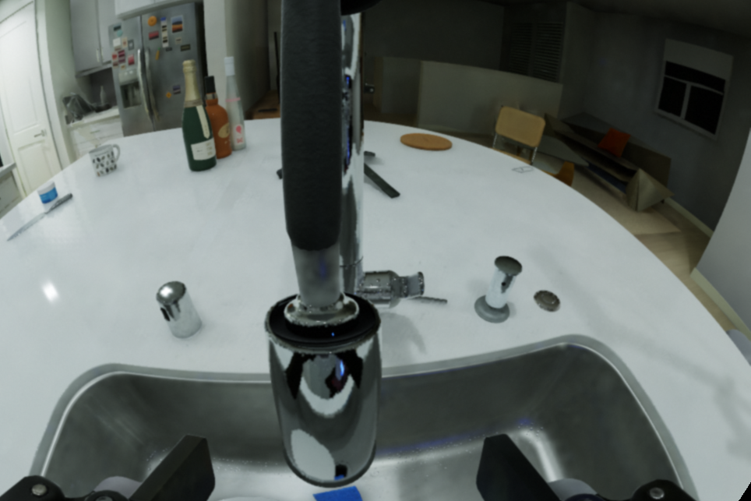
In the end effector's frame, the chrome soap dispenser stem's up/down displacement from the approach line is 1.4 in up.
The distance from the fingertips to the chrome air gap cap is 12.4 in.
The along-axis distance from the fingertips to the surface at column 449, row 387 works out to 11.3 in.
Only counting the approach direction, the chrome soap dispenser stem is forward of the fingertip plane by 10.4 in.
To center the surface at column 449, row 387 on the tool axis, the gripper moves 5.1 in right and 4.4 in down.
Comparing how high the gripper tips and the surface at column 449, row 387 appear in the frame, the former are lower.
